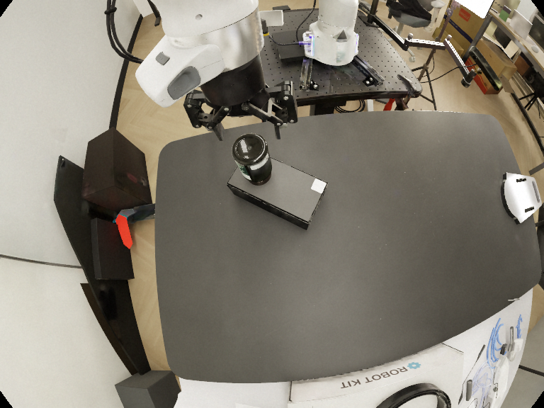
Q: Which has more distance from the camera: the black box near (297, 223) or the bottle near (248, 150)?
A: the black box
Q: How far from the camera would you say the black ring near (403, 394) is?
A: 11.5 inches
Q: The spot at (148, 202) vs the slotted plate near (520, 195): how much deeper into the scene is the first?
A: 35.2 inches
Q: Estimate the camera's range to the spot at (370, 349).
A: 16.8 inches
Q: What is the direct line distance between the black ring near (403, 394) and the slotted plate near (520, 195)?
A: 29.5 inches
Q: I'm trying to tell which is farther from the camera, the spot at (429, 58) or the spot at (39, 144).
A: the spot at (429, 58)
